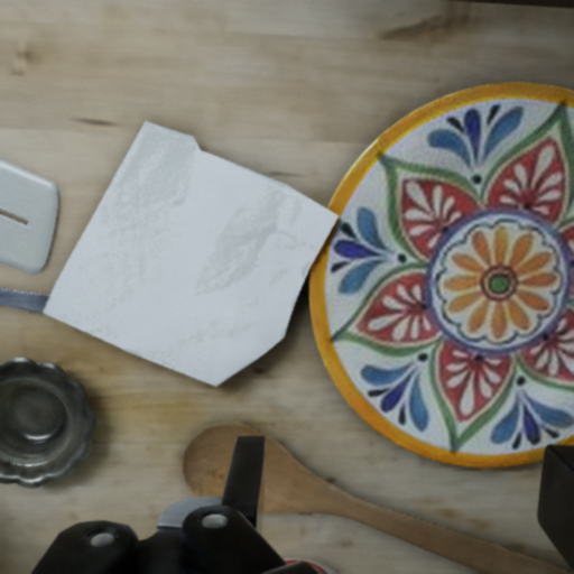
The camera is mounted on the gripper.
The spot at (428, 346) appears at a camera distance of 446 mm.
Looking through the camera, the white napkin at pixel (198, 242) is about 414 mm away.
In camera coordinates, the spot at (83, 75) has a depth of 407 mm.
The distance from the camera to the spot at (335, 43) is 411 mm.
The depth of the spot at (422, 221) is 429 mm.
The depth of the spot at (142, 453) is 457 mm.
